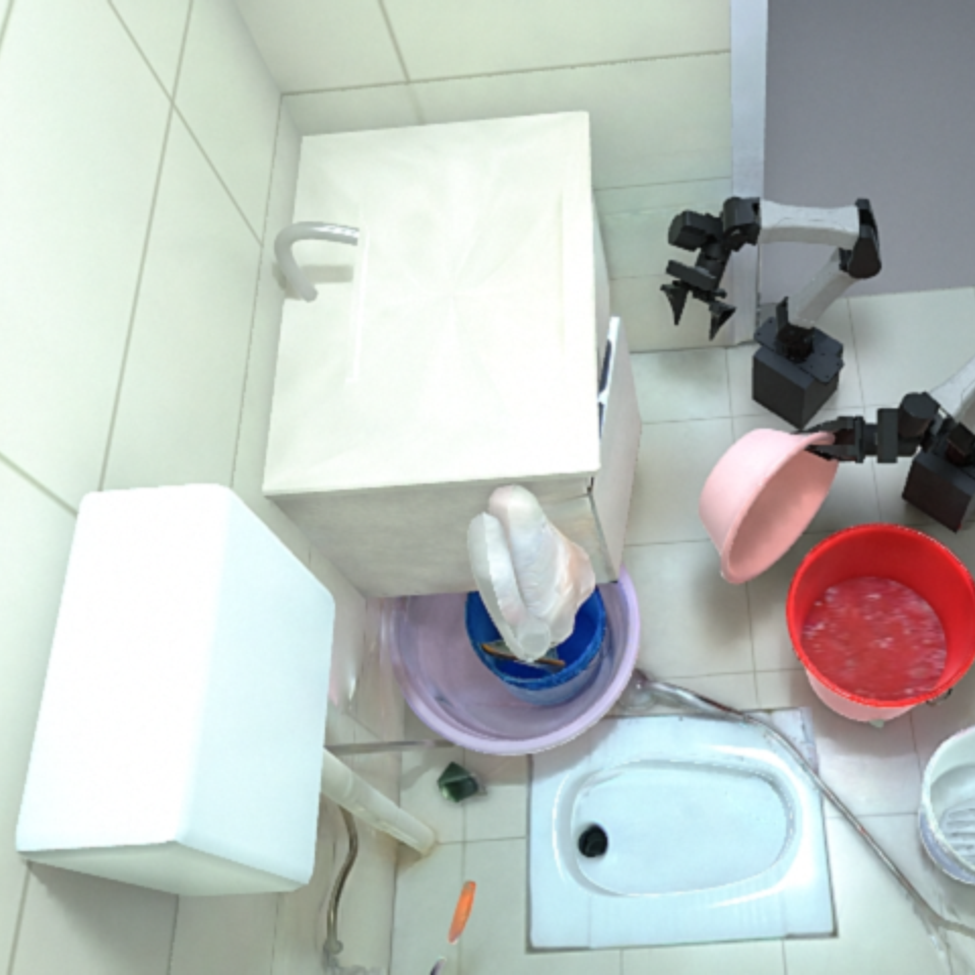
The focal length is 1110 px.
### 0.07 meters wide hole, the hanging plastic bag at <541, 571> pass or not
No

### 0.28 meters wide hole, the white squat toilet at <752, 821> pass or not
No

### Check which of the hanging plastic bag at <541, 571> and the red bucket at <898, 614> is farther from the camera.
the red bucket

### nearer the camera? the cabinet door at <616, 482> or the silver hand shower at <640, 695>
I'd say the cabinet door.

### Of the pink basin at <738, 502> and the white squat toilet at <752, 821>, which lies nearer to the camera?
That's the pink basin.

